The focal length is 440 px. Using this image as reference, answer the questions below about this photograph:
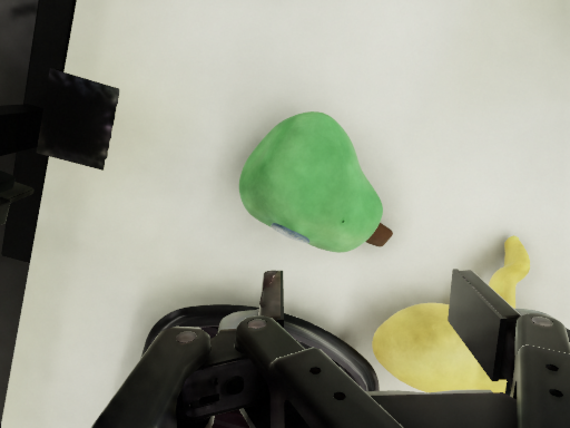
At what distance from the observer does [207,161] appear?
27.1 cm

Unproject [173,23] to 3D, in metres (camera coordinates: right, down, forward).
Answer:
(-0.063, -0.108, 0.249)

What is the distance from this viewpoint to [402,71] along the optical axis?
25.8 cm

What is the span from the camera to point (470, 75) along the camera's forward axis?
10.20 inches

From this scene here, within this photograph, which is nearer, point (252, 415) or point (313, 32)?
point (252, 415)

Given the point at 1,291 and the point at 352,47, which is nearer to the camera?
the point at 352,47

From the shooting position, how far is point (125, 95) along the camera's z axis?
259 mm

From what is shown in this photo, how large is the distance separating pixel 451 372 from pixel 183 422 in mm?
178

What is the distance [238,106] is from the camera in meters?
0.26

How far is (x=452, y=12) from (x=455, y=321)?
0.18m

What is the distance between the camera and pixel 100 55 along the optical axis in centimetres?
25.3

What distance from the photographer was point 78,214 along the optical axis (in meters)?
0.28

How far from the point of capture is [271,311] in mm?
131

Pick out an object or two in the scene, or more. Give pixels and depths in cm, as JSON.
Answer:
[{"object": "green toy pear", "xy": [295, 180], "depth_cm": 21.3}]

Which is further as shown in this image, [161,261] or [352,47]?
[161,261]

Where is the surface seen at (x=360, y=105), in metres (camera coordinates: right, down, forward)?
(0.045, -0.065, 0.263)

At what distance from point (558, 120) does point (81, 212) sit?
0.30 meters

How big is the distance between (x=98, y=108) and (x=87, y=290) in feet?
0.39
